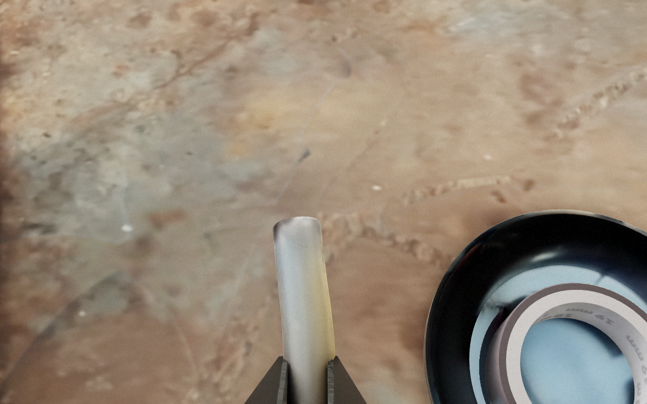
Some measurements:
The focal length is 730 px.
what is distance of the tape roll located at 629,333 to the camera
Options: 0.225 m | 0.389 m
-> 0.225 m
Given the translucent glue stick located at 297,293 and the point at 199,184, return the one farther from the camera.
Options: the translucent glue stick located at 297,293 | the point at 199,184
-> the point at 199,184
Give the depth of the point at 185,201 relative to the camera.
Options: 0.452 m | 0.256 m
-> 0.256 m
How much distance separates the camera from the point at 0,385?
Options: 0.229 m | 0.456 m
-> 0.229 m
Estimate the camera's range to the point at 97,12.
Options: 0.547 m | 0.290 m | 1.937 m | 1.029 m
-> 0.290 m
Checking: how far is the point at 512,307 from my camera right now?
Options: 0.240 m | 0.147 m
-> 0.240 m
